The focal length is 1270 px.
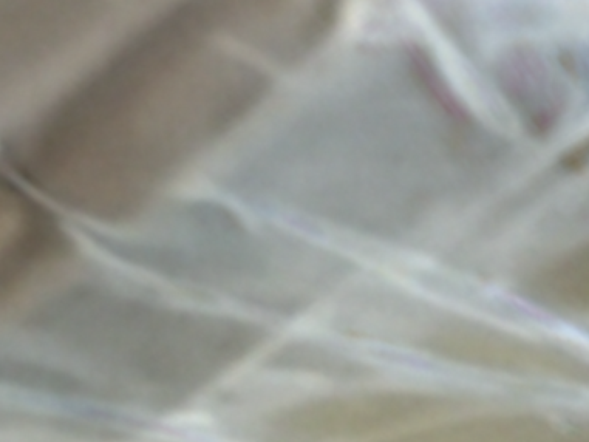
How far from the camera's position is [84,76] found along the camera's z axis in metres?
0.091

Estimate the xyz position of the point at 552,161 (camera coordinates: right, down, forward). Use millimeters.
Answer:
(19, -4, 98)

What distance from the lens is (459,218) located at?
0.101m

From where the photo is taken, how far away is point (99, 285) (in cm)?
10.2

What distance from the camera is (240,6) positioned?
89mm

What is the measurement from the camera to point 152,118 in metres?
0.093

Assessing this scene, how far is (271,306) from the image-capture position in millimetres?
105

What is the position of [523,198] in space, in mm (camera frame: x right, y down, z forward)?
(17, -2, 100)

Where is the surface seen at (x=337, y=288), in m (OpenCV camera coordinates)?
(0.003, 0.005, 0.104)

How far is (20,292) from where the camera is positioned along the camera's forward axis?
0.102 m

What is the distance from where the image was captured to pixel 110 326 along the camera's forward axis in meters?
0.105

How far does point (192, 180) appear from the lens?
9.7cm
